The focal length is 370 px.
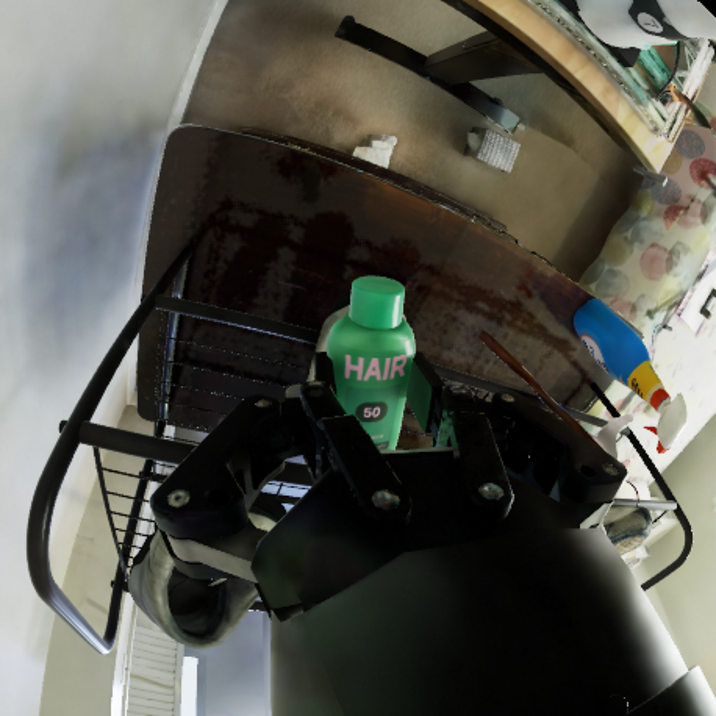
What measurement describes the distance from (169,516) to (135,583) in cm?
26.3

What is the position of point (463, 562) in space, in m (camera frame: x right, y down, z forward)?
(0.014, 0.026, 0.042)

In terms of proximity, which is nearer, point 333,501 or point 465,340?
point 333,501

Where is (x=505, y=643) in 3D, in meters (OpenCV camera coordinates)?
(0.017, 0.030, 0.030)

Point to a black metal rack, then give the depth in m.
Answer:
[119, 440], 0.183 m

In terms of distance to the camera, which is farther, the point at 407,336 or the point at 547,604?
the point at 407,336

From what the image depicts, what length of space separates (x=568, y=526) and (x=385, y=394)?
0.101 m

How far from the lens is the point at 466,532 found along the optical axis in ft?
0.243

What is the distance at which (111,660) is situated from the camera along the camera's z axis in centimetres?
62.2

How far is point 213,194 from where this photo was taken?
0.399 m

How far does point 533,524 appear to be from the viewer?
3.00 inches

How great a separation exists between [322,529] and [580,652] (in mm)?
58

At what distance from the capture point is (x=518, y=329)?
0.585 meters

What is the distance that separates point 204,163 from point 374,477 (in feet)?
1.416

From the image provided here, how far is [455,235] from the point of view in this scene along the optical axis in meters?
0.478

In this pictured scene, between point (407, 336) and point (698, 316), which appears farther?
point (698, 316)

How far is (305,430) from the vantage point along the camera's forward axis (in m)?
0.123

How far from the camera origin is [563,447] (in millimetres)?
105
